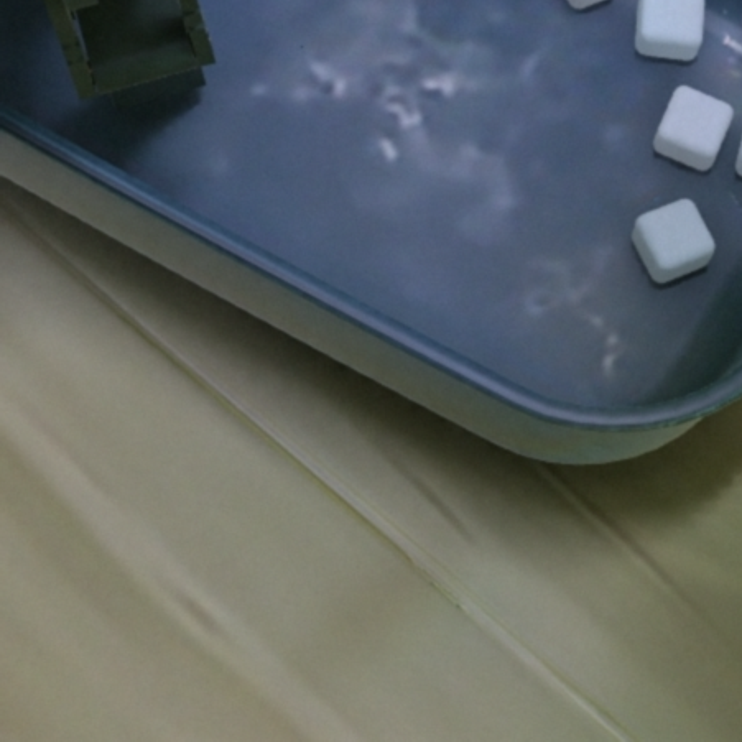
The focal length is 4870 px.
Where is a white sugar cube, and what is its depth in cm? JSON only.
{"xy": [690, 114], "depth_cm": 123.1}
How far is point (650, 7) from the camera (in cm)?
124.1
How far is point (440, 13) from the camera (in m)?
1.245
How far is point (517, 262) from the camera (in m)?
1.222
